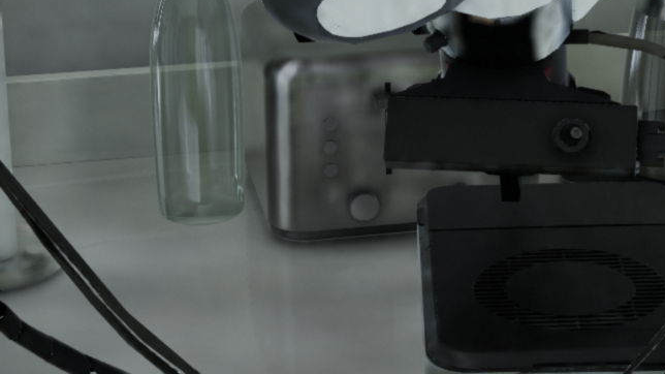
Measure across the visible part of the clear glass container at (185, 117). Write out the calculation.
Physical span ≈ 9.7 cm
Edge pixels: (149, 95), (243, 92)
Span in the image = √((243 − 149)² + (95 − 92)²) = 94 px
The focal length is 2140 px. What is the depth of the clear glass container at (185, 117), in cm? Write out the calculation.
Depth = focal length × physical span / span in the image = 2140 × 9.7 / 94 = 220.8 cm
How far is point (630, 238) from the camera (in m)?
1.340
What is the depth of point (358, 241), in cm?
222.6
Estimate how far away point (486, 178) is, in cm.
224.4
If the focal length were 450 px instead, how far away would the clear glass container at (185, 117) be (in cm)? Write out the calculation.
Depth = focal length × physical span / span in the image = 450 × 9.7 / 94 = 46.4 cm
